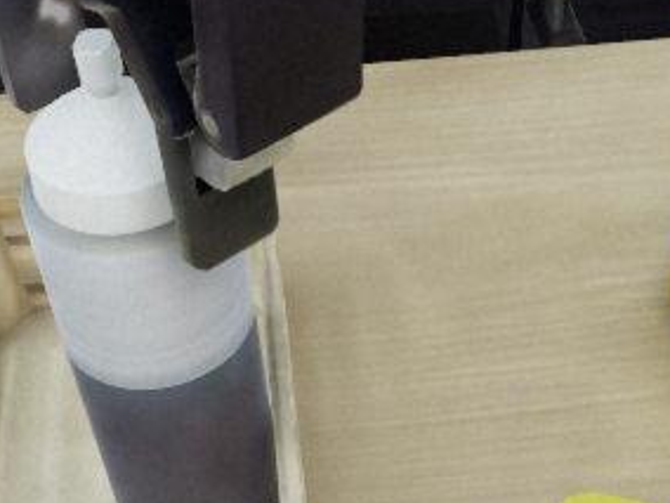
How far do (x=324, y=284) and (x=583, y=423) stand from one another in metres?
0.107

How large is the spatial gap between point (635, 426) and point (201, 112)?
0.787 ft

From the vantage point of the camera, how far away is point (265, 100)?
202 millimetres

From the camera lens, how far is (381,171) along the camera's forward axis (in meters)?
0.498

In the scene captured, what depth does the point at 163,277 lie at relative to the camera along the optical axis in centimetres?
27.3

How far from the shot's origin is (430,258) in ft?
1.515

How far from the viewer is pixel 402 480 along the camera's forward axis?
0.393 meters

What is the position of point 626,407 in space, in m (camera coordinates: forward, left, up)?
(0.408, -0.094, -0.050)

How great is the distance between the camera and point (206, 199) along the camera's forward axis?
24.5 centimetres

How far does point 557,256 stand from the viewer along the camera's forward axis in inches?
18.06

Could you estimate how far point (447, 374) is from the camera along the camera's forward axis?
423 mm

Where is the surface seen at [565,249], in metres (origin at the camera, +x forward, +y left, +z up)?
(0.461, -0.084, 0.001)

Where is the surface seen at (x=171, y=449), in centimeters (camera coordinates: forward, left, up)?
(31.4, 4.1, -5.0)

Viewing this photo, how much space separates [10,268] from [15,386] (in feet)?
0.132

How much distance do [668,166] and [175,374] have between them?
0.263 meters

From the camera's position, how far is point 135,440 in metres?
0.312
